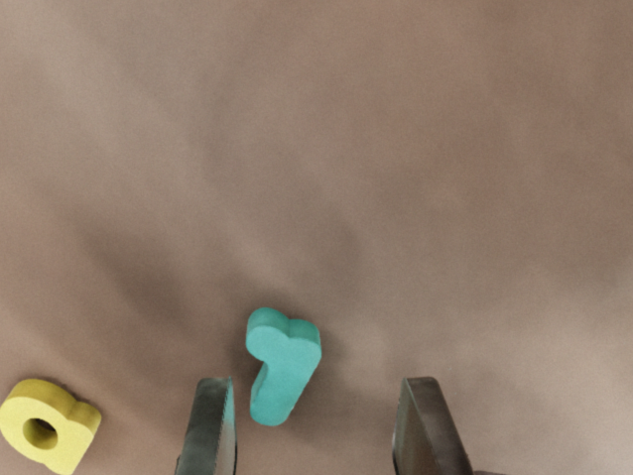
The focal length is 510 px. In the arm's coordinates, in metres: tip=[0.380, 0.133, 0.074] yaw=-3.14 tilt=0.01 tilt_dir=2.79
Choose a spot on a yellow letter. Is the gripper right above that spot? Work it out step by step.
Yellow letter: at (32, 444)
Going straight down, the gripper lands at: (307, 360)
Gap right in the image ≈ -0.072 m
Gap up in the image ≈ -0.027 m
Image right, in the arm's axes = (cos(yaw), sin(yaw)) = (cos(-3.14), sin(-3.14)) = (-1.000, -0.002)
Image up, in the arm's axes = (-sin(yaw), cos(yaw)) = (0.002, -1.000)
Move = gap right × image right + gap up × image up = -0.072 × (-1.000, -0.002) + (-0.027) × (0.002, -1.000) = (0.072, 0.027) m
Goal = tip + move = (0.380, 0.133) + (0.072, 0.027) = (0.452, 0.160) m
Distance to move = √(0.072² + 0.027²) = 0.077 m
Lined up (within 0.02 m)? 0.077 ≥ 0.02, so no
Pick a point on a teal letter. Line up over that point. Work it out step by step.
Teal letter: at (288, 344)
Going straight down, the gripper lands at: (307, 360)
Gap right in the image ≈ -0.004 m
Gap up in the image ≈ 0.010 m
Image right, in the arm's axes = (cos(yaw), sin(yaw)) = (cos(-3.14), sin(-3.14)) = (-1.000, -0.002)
Image up, in the arm's axes = (-sin(yaw), cos(yaw)) = (0.002, -1.000)
Move = gap right × image right + gap up × image up = -0.004 × (-1.000, -0.002) + 0.010 × (0.002, -1.000) = (0.004, -0.010) m
Goal = tip + move = (0.380, 0.133) + (0.004, -0.010) = (0.384, 0.123) m
Distance to move = √(0.004² + (-0.010)²) = 0.011 m
Lined up before the move (within 0.02 m)? 0.011 < 0.02, so yes
